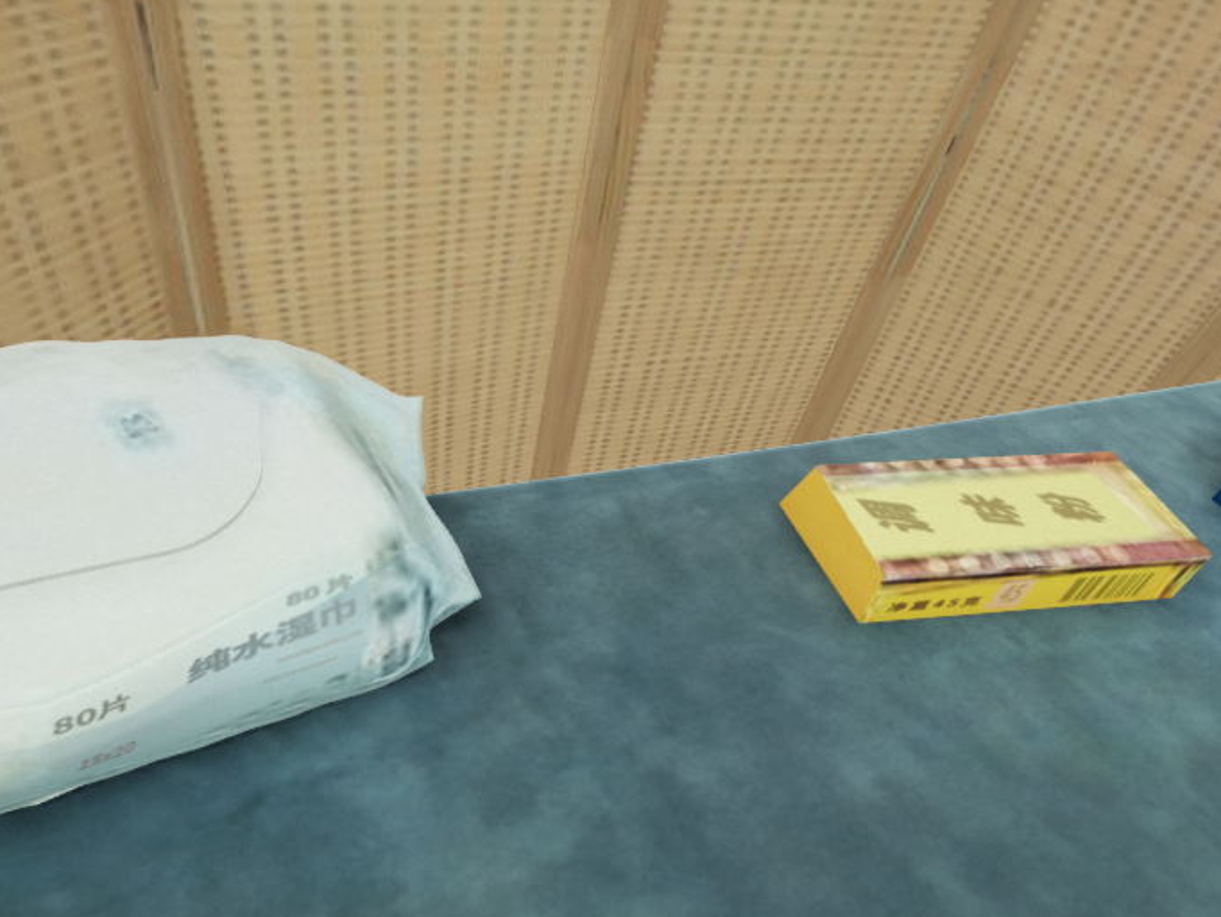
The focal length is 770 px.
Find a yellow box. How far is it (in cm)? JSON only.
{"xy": [872, 556], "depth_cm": 23.9}
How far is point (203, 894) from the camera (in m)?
0.171
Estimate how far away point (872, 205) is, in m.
1.075
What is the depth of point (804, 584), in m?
0.256
